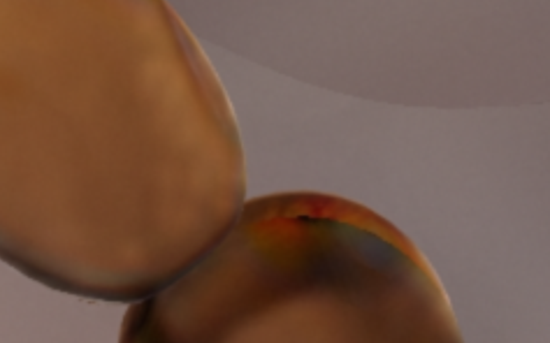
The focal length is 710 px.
- From the camera, how far is the potato at (x=149, y=144) in cm? Roughly is fine. Leave out the unit.
= 11
- Can you tell how far the surface at (x=432, y=318) is from the camera in cm? Roughly is fine. Leave out the unit.
= 13
- camera to the surface at (x=163, y=267) distance pls
I need it in cm. Roughly is fine. Leave out the unit.
= 13
- State how much farther from the camera the surface at (x=270, y=207) is than the surface at (x=179, y=140). I need it in cm. Roughly is fine. Leave out the unit.
= 2
- Report the depth value at the surface at (x=386, y=225). I need it in cm. Roughly is fine. Leave out the unit.
= 14
- How much distance lies between the surface at (x=386, y=225) and the potato at (x=149, y=144), point to point in cm? Roughly is fine. Leave out the unit.
= 5
